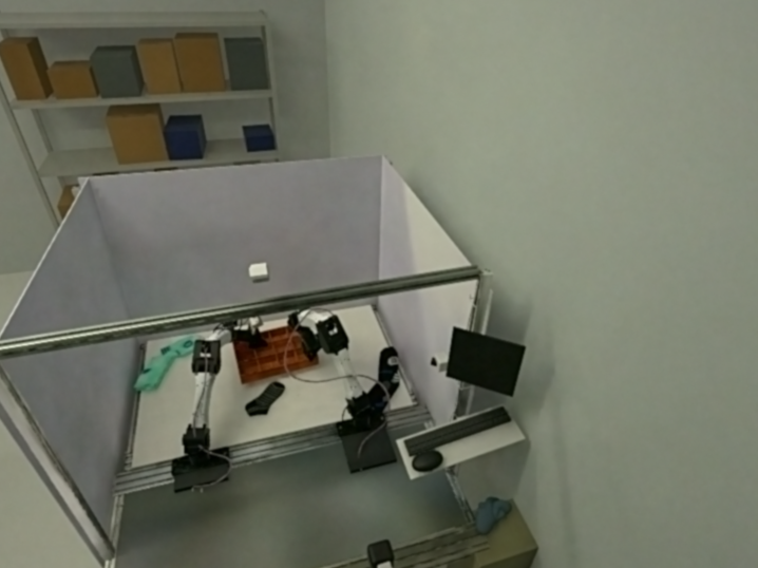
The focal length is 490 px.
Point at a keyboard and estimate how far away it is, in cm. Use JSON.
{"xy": [456, 433], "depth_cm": 156.6}
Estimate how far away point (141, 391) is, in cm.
209.5
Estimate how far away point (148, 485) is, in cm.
175.7
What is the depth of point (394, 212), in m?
2.12
